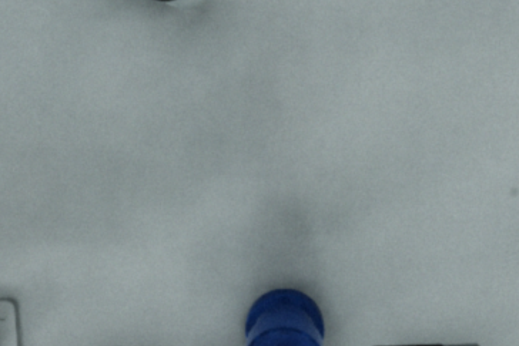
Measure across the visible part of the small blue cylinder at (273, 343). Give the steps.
True size ≈ 1.2 cm
Opposite edges: (245, 343), (323, 343)
Size in the image = 323 - 245 = 78 px
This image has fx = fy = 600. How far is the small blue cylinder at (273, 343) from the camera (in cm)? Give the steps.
Distance = focal length × true size / size in the image = 600 × 1.2 / 78 = 9.2 cm
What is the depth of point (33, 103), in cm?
10.6
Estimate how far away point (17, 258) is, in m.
0.110
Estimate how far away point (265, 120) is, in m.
0.106
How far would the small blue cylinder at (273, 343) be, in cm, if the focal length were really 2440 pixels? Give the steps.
Distance = focal length × true size / size in the image = 2440 × 1.2 / 78 = 37.5 cm
